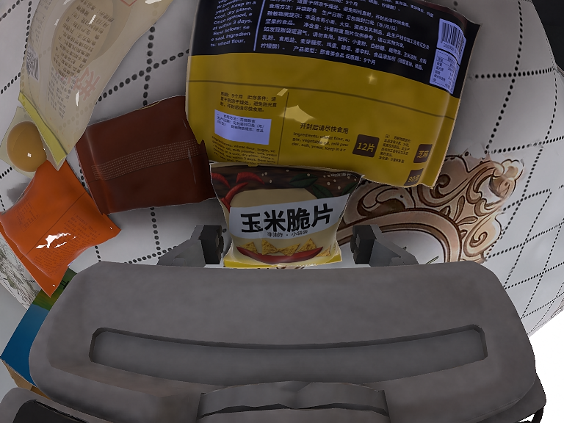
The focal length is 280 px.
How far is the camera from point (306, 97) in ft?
0.41

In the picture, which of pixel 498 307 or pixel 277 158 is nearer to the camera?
pixel 498 307

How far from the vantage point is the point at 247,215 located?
149mm

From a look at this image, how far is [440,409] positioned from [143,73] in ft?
0.65

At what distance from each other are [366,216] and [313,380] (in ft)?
0.45

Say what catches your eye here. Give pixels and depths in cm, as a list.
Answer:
- orange snack bag [71, 225]: 15.4 cm
- dark red snack packet [115, 170]: 14.5 cm
- yellow edged snack bag [55, 84]: 10.3 cm

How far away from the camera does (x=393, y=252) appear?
135 millimetres

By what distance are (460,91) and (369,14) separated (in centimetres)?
7.7

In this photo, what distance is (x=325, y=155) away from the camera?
0.14 meters

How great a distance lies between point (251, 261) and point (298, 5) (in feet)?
0.48

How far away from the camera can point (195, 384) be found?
2.73 inches

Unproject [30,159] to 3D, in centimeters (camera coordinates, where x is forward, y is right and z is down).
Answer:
(13.4, -16.9, -3.5)

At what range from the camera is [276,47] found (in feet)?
0.37

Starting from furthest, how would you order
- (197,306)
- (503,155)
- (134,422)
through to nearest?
1. (503,155)
2. (197,306)
3. (134,422)

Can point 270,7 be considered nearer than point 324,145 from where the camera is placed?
Yes

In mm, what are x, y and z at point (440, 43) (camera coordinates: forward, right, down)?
(115, 84, -89)

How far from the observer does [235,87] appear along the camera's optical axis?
0.399 ft

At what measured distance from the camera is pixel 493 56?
0.409 ft
